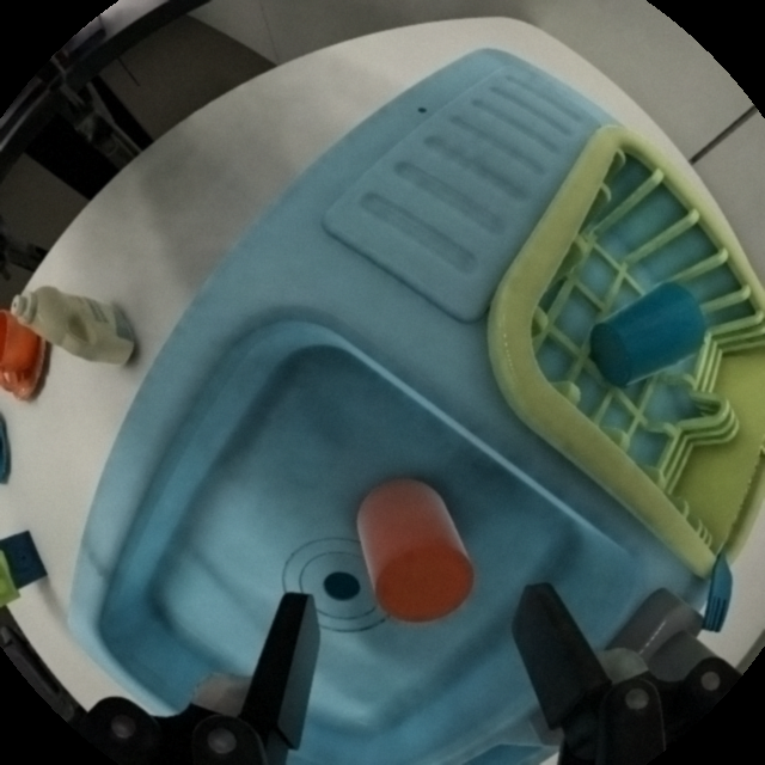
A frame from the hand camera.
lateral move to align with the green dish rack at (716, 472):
Right: 0.156 metres
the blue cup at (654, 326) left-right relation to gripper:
Right
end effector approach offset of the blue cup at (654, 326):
0.041 metres
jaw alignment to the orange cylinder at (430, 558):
Right: 0.004 metres; up: 0.008 metres
